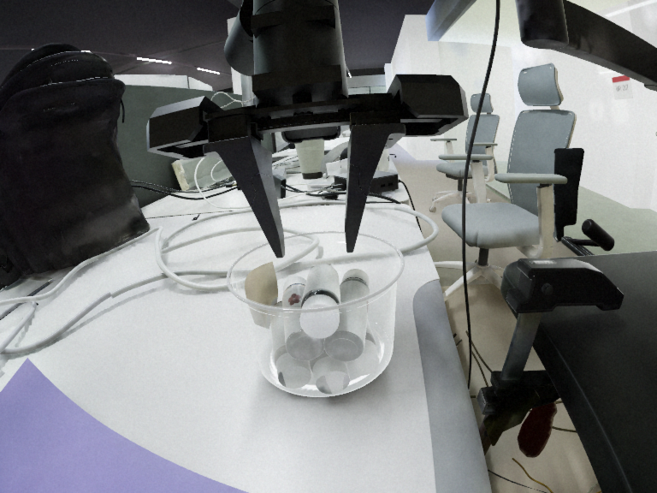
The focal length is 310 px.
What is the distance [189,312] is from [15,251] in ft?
1.550

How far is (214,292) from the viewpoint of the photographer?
0.325m

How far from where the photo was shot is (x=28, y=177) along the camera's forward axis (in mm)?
343

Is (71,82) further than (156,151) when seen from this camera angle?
Yes

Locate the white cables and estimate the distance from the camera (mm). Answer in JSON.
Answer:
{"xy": [195, 271], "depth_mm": 351}

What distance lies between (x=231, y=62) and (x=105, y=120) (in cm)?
43.5

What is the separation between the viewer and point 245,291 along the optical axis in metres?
0.213

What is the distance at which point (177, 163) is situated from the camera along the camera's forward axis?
39.79 inches

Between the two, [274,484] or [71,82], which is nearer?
[274,484]

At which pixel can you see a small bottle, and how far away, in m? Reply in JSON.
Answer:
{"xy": [322, 277], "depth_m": 0.199}

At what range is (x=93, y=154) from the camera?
18.25 inches

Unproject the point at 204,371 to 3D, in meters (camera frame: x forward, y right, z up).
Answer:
(0.210, -0.093, -0.094)

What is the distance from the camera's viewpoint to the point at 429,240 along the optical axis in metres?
0.379

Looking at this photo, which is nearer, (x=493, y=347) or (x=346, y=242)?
(x=346, y=242)

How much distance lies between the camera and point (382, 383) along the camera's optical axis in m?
0.190

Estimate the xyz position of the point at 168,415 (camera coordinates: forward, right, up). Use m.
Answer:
(0.168, -0.106, -0.113)

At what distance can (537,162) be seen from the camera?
125.2 cm

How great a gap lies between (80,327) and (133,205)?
358mm

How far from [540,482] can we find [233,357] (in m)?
0.946
